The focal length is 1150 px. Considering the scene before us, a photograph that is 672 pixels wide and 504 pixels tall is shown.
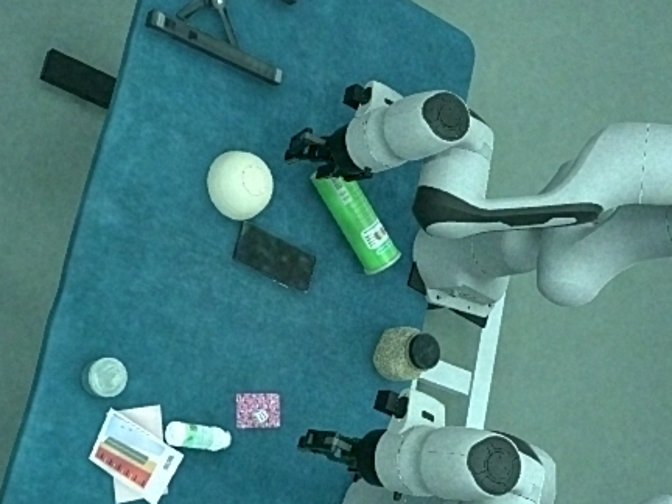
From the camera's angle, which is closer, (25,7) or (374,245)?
(374,245)

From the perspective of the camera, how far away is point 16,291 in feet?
7.918

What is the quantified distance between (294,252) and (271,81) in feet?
0.968

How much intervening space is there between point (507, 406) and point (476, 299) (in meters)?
1.130

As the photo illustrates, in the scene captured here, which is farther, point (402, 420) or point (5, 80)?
point (5, 80)

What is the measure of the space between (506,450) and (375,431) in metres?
0.212

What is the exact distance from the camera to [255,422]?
6.164ft

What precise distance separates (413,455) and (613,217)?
61.4cm

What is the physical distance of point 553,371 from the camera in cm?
335.1

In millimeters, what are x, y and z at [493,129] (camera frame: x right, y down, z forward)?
(454, -350, 3333)

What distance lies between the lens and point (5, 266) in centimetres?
240.7

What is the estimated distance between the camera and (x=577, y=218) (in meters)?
1.580

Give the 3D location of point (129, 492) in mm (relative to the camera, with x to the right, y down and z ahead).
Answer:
(-314, 367, 1728)

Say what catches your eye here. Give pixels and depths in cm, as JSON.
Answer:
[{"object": "jar", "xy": [394, 361], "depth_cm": 199.9}, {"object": "black smartphone", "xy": [283, 266], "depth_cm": 194.6}, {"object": "green chips can", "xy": [374, 254], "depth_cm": 200.4}, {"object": "postcard", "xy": [123, 458], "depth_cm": 172.7}, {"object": "pink card", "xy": [271, 406], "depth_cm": 190.1}]

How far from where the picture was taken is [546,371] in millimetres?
3336

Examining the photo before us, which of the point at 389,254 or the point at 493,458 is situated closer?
the point at 493,458

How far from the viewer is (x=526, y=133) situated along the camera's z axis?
3413 millimetres

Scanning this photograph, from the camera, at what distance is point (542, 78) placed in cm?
348.3
